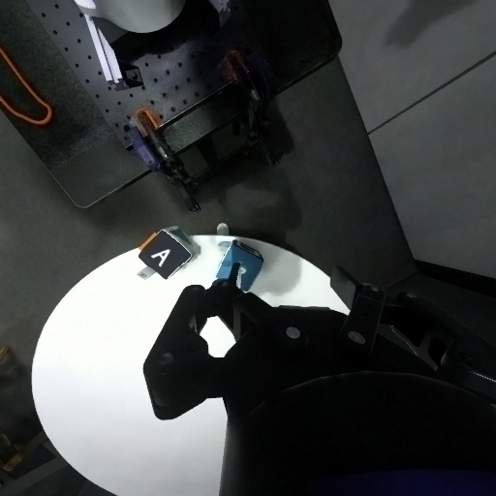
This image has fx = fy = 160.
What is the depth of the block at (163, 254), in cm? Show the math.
Physical size ≈ 12.4 cm
Edge pixels: (141, 277), (185, 233)
Size in the image = √((185 - 141)² + (277 - 233)²) = 62 px
Depth = focal length · physical size / size in the image = 160 · 12.4 / 62 = 32.0 cm
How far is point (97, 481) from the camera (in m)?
0.525
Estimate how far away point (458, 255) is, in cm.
95.6
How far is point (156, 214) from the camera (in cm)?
108.3
